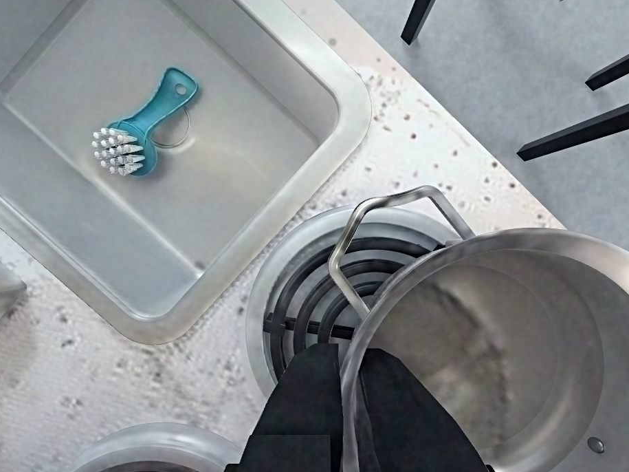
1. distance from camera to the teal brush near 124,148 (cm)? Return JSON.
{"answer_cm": 18.3}
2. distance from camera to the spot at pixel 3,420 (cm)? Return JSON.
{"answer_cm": 15.3}
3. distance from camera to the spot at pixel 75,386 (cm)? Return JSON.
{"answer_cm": 15.1}
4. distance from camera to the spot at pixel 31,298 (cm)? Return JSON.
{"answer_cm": 14.9}
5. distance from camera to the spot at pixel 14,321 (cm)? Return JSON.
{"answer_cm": 15.0}
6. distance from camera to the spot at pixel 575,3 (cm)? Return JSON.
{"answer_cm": 68.4}
